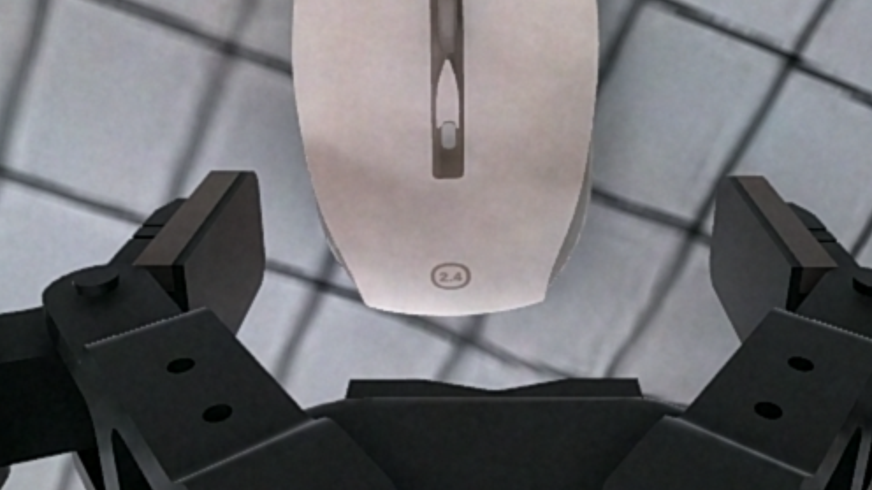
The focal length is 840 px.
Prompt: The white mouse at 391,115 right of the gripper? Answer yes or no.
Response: No.

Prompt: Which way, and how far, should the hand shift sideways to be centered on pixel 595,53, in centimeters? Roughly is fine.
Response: Right by 2 cm.

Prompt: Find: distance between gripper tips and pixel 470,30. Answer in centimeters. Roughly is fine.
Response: 3 cm.

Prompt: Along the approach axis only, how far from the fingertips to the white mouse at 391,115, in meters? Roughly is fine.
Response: 0.01 m.

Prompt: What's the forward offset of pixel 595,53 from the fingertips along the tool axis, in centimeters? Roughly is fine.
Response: 2 cm.

